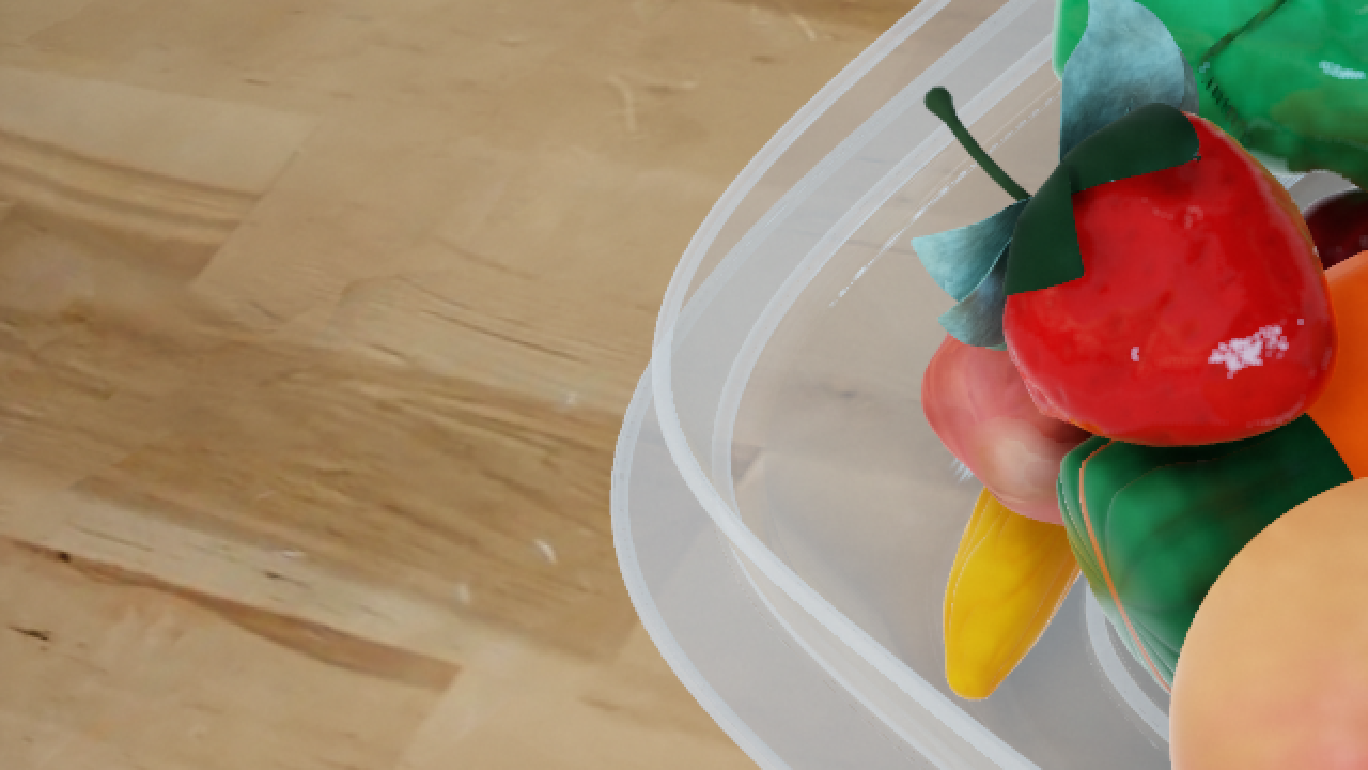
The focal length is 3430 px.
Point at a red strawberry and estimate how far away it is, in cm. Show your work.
Pixel: (1146, 321)
Endpoints: (958, 340), (1265, 169)
Apparent size = √((1265 − 958)² + (340 − 169)²) = 351 px
Physical size ≈ 3.8 cm
Depth = focal length × physical size / apparent size = 3430 × 3.8 / 351 = 37.1 cm
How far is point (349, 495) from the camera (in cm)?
48.6
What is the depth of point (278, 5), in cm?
58.2
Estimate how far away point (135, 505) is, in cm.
50.4
